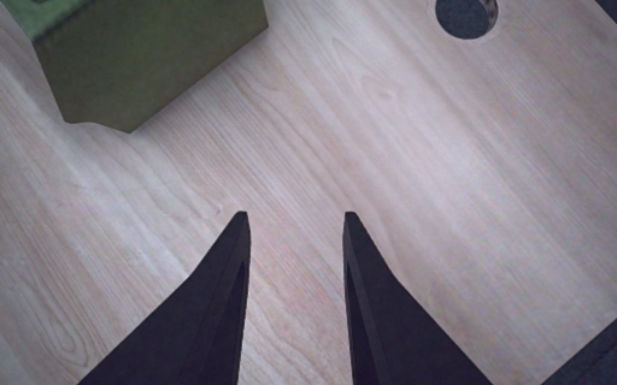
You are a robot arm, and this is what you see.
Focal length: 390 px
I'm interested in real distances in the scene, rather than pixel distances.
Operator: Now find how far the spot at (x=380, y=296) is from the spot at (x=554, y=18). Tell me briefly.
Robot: roughly 332 millimeters
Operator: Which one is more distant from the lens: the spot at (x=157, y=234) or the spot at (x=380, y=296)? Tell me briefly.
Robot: The spot at (x=157, y=234) is farther.
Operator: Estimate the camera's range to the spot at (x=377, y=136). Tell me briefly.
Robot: It's 300 millimeters away.
